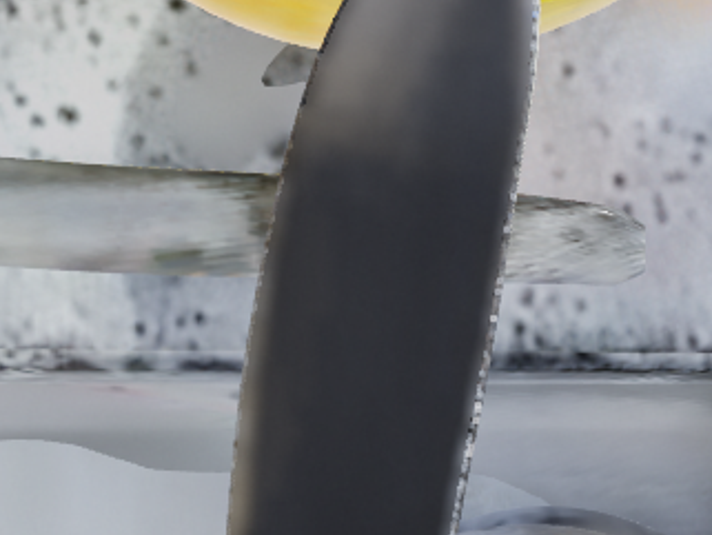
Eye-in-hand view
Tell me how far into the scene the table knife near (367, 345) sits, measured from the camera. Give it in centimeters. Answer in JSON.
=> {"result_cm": 9}
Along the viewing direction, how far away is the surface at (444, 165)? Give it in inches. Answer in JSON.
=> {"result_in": 3}
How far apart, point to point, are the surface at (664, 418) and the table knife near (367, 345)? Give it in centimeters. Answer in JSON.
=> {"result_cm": 24}
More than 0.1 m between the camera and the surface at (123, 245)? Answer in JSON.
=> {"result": true}
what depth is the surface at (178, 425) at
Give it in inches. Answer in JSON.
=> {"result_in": 12}
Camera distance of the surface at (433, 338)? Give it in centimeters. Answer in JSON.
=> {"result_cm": 9}
